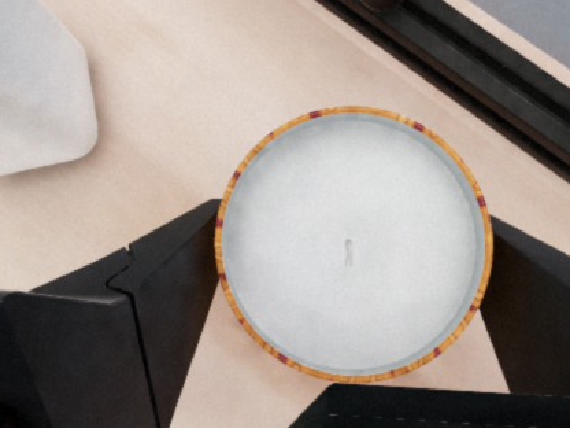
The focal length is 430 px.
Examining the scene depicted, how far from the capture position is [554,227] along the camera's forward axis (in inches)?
6.54

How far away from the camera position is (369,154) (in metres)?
0.10

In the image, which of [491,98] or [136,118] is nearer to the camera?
[491,98]

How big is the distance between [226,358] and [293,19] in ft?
0.47

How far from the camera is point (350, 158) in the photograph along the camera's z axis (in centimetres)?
10.0

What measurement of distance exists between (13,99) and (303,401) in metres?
0.14

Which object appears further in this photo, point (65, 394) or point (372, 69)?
point (372, 69)

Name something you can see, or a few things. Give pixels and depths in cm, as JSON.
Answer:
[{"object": "orange-rimmed white candle", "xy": [328, 206], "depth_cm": 9.9}]

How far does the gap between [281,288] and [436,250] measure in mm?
36

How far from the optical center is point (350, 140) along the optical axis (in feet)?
0.33

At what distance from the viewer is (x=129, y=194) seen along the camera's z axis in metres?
0.18

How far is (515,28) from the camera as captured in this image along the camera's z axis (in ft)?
3.25

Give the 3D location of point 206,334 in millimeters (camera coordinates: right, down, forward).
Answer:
(-31, 48, 174)

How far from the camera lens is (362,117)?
95mm

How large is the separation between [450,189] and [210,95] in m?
0.12

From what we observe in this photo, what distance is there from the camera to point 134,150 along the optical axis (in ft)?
0.60

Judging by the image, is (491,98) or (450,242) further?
(491,98)

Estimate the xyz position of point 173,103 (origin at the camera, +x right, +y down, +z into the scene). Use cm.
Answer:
(-4.7, -4.7, 18.4)
